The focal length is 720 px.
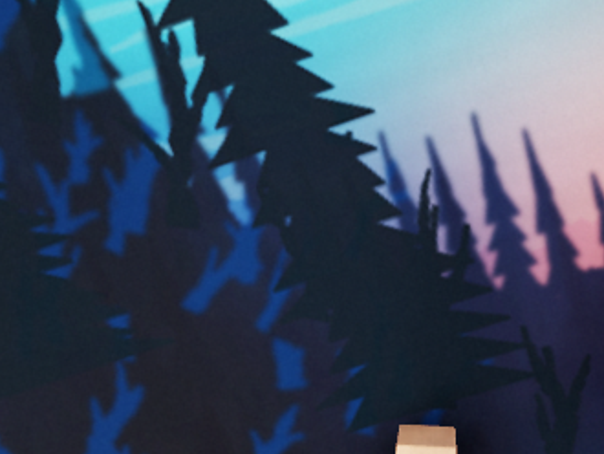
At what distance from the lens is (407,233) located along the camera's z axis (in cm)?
23.7

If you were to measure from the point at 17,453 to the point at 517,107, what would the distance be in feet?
0.70

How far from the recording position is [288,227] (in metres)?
0.24

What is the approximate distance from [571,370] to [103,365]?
163 millimetres

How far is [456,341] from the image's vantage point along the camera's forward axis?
237mm

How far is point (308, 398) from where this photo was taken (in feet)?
0.81

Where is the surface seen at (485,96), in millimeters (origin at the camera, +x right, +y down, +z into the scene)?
(59, -41, 229)

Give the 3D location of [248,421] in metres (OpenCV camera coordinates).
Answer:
(-0.019, 0.070, 0.253)

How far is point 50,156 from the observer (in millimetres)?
258

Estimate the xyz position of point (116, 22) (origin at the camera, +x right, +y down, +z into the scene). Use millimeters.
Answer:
(-55, -61, 250)

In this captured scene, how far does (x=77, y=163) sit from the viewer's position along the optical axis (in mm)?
256

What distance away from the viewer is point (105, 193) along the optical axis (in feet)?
0.84

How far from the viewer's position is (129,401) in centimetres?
26.1

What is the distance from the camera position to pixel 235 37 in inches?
9.57
